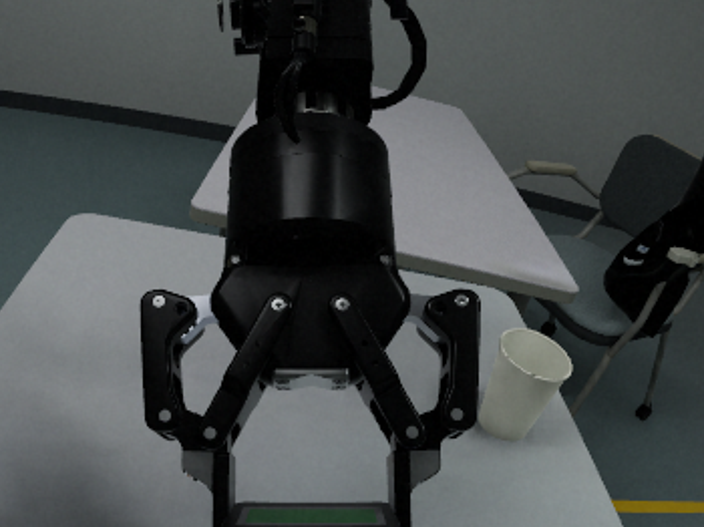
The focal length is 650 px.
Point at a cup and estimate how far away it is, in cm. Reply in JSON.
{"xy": [532, 357], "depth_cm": 60.6}
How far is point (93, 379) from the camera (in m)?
0.54
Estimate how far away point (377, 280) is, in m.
0.27
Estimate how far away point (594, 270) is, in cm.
181.9
